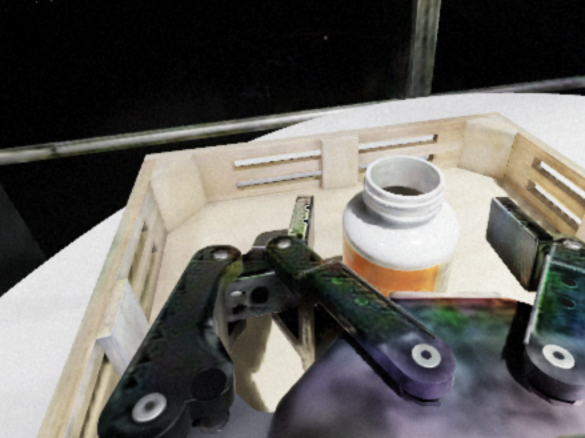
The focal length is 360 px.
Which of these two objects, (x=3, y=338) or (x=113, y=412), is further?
(x=3, y=338)

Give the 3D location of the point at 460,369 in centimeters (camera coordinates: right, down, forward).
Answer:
(3.5, 3.0, 7.6)

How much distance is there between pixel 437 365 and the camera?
0.070 m

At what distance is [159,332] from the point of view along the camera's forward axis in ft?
0.291

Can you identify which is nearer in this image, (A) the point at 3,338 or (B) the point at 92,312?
(B) the point at 92,312

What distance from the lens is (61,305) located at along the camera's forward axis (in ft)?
0.830

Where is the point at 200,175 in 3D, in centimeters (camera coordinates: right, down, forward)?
(-6.8, -3.8, 29.2)

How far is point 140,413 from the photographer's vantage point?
0.072 metres

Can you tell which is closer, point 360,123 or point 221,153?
point 221,153

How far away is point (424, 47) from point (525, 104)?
345mm

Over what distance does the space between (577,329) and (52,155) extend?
0.913 metres

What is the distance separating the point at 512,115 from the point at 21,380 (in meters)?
0.487

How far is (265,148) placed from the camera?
0.284 meters

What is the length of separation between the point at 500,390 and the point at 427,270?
0.088 m

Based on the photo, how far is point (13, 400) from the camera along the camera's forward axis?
0.212 metres

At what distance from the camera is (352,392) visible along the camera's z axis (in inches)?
2.92

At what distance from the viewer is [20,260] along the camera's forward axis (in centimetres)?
103.8

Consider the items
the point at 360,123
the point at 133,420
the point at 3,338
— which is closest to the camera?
the point at 133,420

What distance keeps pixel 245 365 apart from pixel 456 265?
0.142 metres

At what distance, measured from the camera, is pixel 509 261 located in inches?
5.34

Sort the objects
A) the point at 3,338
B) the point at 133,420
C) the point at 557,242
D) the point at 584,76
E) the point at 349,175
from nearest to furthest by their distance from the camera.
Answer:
the point at 133,420, the point at 557,242, the point at 3,338, the point at 349,175, the point at 584,76

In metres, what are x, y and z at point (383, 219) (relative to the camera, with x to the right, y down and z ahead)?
(0.041, -0.002, 0.157)

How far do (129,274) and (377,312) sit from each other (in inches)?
6.84
